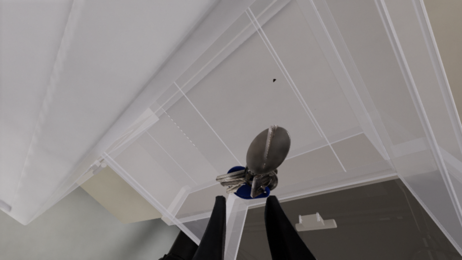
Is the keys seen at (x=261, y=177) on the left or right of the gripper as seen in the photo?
Should be right.
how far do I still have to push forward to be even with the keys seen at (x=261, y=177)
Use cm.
Roughly 2.1 cm.
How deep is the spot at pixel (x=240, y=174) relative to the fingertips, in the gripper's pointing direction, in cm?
The spot at pixel (x=240, y=174) is 3.3 cm ahead.
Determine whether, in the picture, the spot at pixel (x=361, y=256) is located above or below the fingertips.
In the picture, the spot at pixel (x=361, y=256) is below the fingertips.
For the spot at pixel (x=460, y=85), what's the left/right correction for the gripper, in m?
0.265 m to the right, roughly.
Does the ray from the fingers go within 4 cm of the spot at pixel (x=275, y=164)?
yep
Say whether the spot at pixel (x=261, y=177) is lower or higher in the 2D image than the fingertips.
The spot at pixel (x=261, y=177) is higher in the 2D image.
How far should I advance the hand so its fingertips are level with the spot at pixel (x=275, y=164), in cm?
2.0 cm in the pointing direction.
